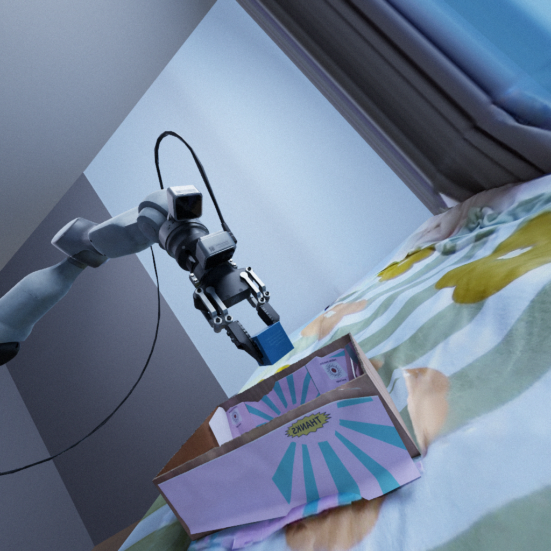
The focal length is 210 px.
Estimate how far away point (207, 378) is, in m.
1.693
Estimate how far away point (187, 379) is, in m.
1.738
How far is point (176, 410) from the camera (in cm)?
176.6
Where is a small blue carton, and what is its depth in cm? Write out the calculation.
Pixel: (271, 351)
Endpoints: (261, 330), (278, 360)
Apparent size = √((278 - 261)² + (360 - 330)²) = 34 px
Physical size ≈ 3.9 cm
Depth = focal length × physical size / apparent size = 210 × 3.9 / 34 = 24.1 cm
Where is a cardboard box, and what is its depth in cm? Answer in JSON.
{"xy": [326, 430], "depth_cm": 22.8}
